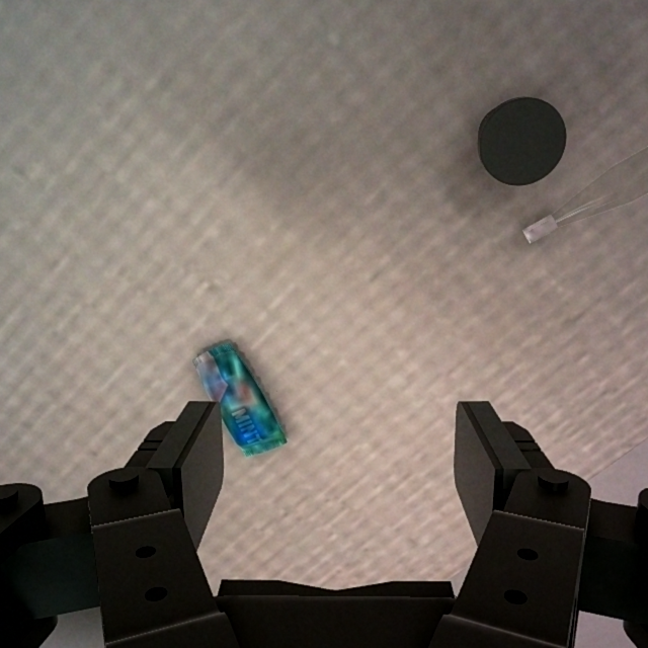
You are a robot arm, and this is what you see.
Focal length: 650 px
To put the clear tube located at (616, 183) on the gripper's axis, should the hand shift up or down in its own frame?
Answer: up
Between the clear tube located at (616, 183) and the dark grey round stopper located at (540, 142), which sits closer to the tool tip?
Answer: the dark grey round stopper
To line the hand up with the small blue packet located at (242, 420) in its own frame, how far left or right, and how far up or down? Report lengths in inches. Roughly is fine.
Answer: 2 inches left, 2 inches down
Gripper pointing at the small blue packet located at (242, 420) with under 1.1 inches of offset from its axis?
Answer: no
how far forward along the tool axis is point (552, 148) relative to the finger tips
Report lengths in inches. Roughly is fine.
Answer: about 4 inches
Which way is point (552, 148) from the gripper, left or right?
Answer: right
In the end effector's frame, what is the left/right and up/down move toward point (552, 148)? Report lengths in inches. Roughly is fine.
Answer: 3 inches right, 3 inches up
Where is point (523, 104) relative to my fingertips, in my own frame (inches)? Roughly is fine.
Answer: 2 inches right, 3 inches up, 4 inches forward
